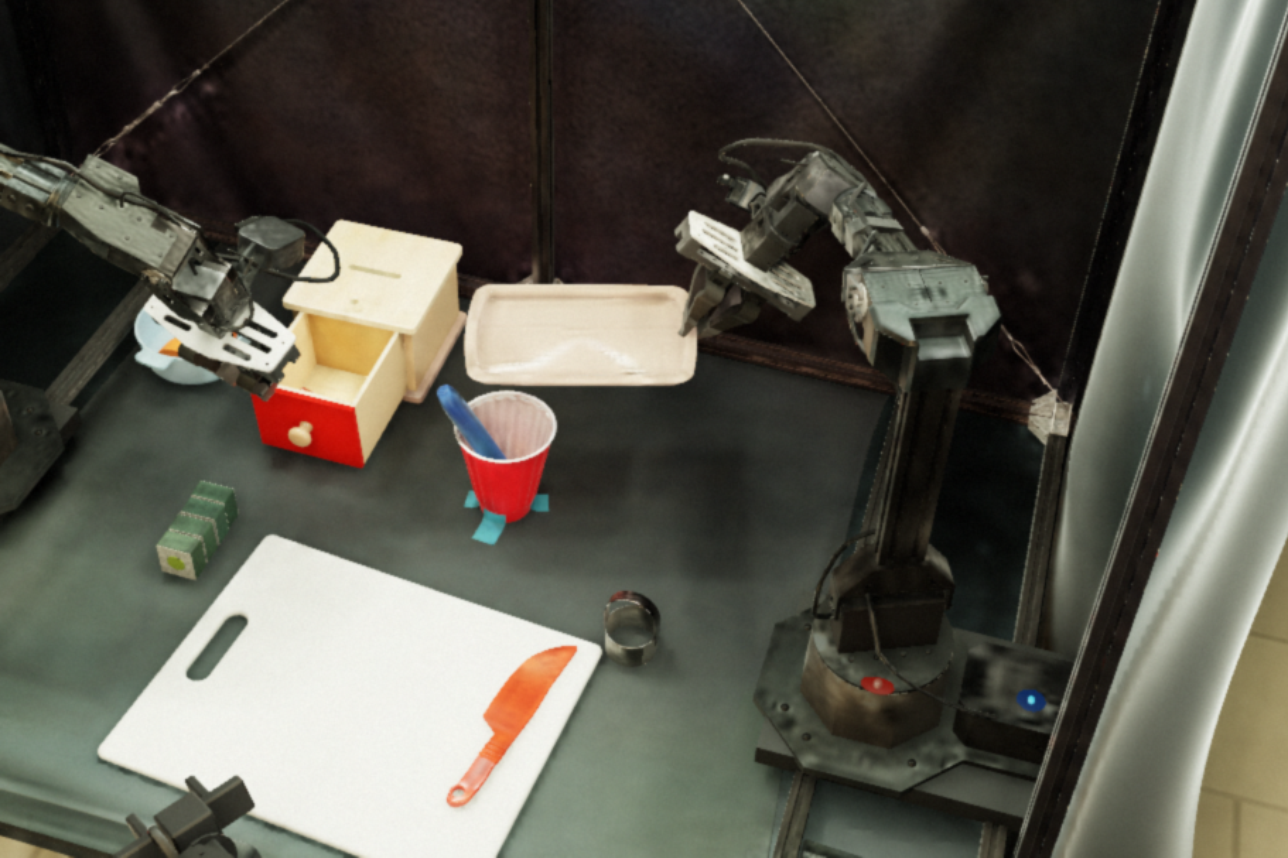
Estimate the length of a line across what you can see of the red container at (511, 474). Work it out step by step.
True size: about 13.1 cm
Edge pixels: (500, 391), (517, 519)
Apparent size = sqrt((517 - 500)^2 + (519 - 391)^2) = 129 px
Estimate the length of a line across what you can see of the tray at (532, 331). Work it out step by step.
True size: about 22.3 cm
Edge pixels: (465, 335), (697, 335)
Apparent size = 697 - 465 = 232 px
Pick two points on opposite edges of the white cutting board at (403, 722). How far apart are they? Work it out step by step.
True size: about 35.9 cm
Edge pixels: (183, 639), (539, 774)
Apparent size = sqrt((539 - 183)^2 + (774 - 639)^2) = 381 px
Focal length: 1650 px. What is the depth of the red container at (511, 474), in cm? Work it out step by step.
Distance from the camera = focal length * true size / apparent size = 1650 * 13.1 / 129 = 167.6 cm
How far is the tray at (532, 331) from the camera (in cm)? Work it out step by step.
Distance from the camera = focal length * true size / apparent size = 1650 * 22.3 / 232 = 158.6 cm
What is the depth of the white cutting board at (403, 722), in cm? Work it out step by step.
Distance from the camera = focal length * true size / apparent size = 1650 * 35.9 / 381 = 155.5 cm
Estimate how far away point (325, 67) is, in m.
1.78
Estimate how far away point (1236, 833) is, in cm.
231.5
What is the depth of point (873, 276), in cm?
123.3
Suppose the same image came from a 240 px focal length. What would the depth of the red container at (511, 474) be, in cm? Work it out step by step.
Distance from the camera = focal length * true size / apparent size = 240 * 13.1 / 129 = 24.4 cm
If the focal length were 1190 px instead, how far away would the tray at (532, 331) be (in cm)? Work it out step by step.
Distance from the camera = focal length * true size / apparent size = 1190 * 22.3 / 232 = 114.4 cm
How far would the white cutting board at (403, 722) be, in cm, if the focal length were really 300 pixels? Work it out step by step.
Distance from the camera = focal length * true size / apparent size = 300 * 35.9 / 381 = 28.3 cm
